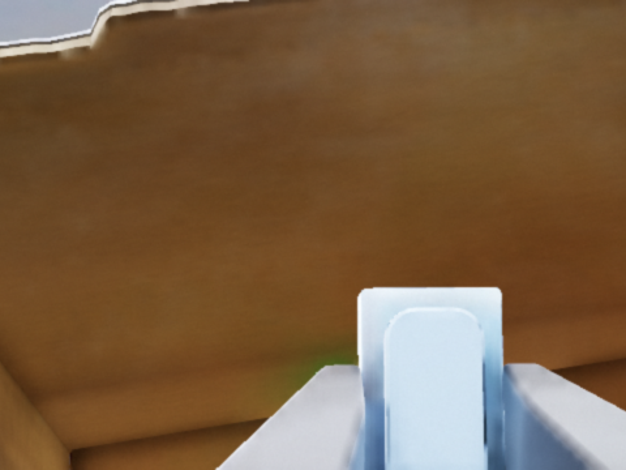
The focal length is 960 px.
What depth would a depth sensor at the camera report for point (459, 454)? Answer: About 102 mm.
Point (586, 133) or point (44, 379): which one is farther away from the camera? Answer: Point (44, 379).
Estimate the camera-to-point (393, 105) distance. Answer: About 161 mm.
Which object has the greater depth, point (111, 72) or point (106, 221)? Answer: Point (106, 221).
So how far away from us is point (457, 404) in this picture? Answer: About 102 mm.
